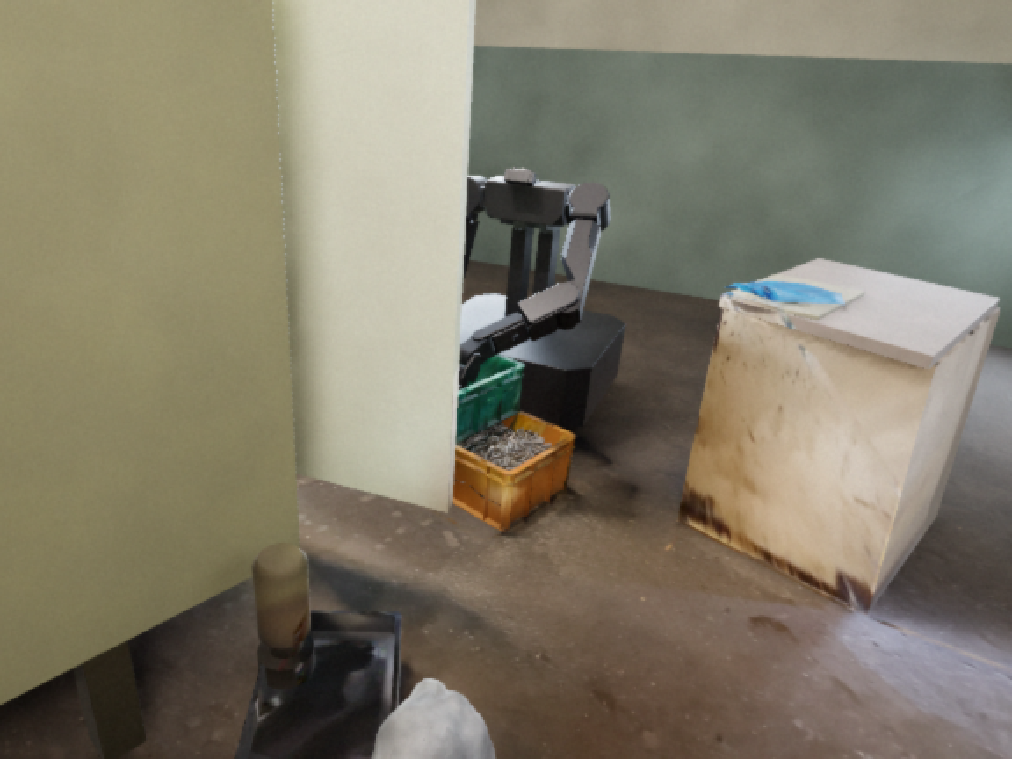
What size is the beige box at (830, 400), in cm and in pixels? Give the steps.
Physical span ≈ 82.9 cm
Edges: (777, 572), (871, 269)
Span in pixels = sqrt((871 - 777)^2 + (572 - 269)^2) = 317 px
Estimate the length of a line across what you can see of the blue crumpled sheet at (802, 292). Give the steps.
Physical span ≈ 22.8 cm
Edges: (741, 290), (841, 294)
Span in pixels = sqrt((841 - 741)^2 + (294 - 290)^2) = 100 px
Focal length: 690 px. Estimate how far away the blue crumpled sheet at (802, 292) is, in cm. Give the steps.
Distance from the camera = focal length * physical span / span in pixels = 690 * 22.8 / 100 = 157.3 cm
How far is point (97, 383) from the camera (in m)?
0.934
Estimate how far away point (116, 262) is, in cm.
90.1
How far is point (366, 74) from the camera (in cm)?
114.2
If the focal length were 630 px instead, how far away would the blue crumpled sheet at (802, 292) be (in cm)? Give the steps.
Distance from the camera = focal length * physical span / span in pixels = 630 * 22.8 / 100 = 143.6 cm
